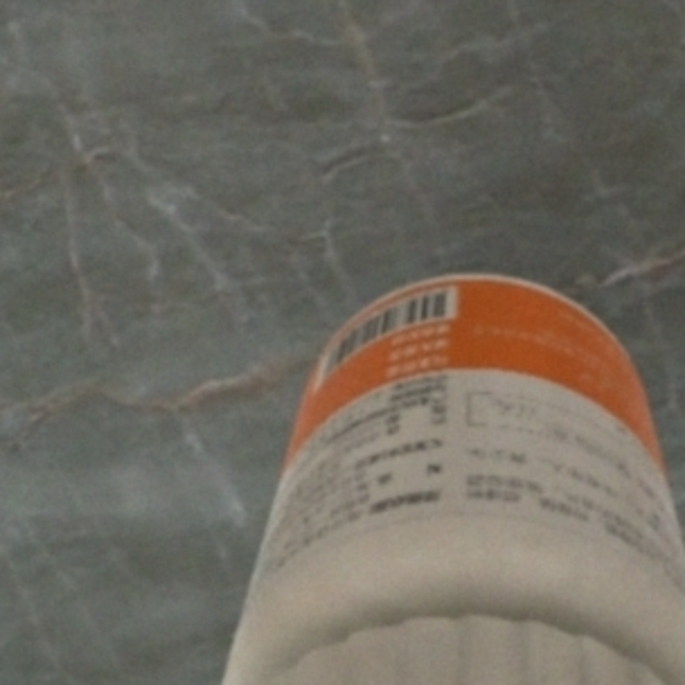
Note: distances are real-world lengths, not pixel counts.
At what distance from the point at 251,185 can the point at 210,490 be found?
5.5cm

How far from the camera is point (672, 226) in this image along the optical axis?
0.585 ft

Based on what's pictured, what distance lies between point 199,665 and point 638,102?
128mm

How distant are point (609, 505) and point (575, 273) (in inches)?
3.43

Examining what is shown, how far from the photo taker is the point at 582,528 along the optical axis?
9.5 centimetres

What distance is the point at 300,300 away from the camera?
7.53 inches

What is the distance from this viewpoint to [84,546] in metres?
0.22

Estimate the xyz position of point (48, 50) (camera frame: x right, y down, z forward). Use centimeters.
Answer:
(-4.2, -4.2, 18.1)

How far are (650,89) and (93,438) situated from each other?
10.7 cm

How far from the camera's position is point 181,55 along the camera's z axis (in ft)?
0.59

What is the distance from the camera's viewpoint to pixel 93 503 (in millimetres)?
212

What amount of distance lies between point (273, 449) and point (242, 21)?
6.9cm

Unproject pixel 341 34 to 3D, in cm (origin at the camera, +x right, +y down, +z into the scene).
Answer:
(0.0, -4.3, 17.4)

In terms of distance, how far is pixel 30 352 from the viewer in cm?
20.2

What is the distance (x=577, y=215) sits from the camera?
0.589 feet

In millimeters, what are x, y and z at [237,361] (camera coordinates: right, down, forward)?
(-17, 3, 197)

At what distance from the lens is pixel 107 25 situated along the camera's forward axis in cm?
17.9
